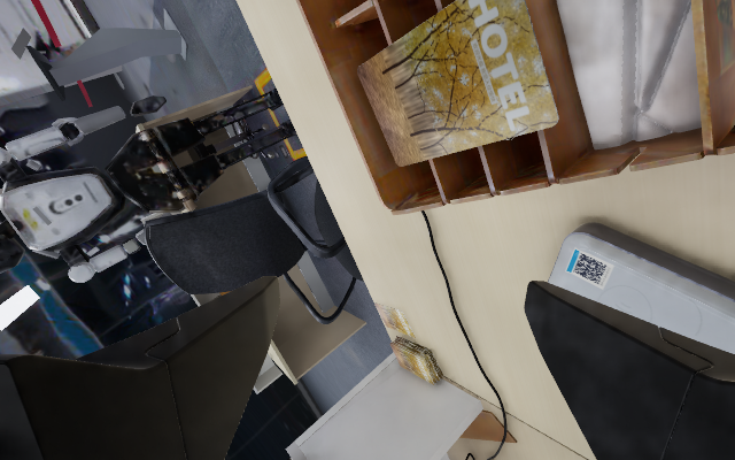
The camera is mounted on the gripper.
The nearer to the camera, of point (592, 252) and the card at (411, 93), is the card at (411, 93).
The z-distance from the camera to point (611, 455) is 0.075 m.
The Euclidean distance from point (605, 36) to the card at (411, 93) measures 0.077 m.
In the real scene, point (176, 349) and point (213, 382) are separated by 0.014 m, point to point.
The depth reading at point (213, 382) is 0.072 m.
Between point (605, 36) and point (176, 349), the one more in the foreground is point (176, 349).
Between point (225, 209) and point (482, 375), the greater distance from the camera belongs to point (225, 209).
